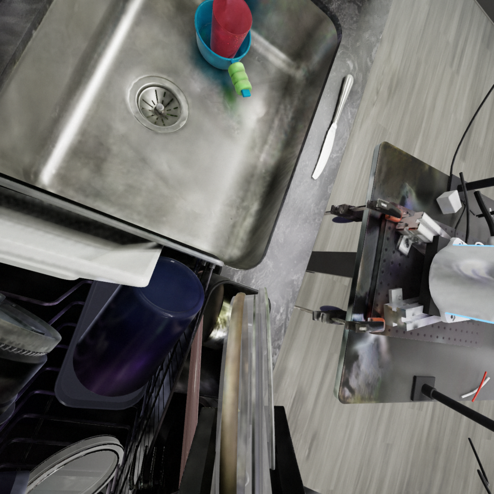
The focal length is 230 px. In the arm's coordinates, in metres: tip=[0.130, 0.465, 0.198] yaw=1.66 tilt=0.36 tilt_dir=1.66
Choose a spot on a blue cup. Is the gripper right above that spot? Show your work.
Blue cup: at (99, 353)
Spot straight below the gripper: (197, 327)
Gap right in the image ≈ -0.071 m
Gap up in the image ≈ -0.014 m
Image right, in the arm's axes = (cos(yaw), sin(yaw)) = (cos(1.66), sin(1.66)) = (-0.089, 0.996)
Image up, in the arm's axes = (-sin(yaw), cos(yaw)) = (-0.996, -0.089)
Move = gap right · image right + gap up · image up = -0.071 · (-0.089, 0.996) + (-0.014) · (-0.996, -0.089) = (0.020, -0.069) m
Goal = tip + move = (0.130, 0.465) + (0.020, -0.069) = (0.150, 0.396) m
Distance to move = √(0.020² + (-0.069)²) = 0.072 m
Lined up (within 0.02 m)? 0.072 ≥ 0.02, so no
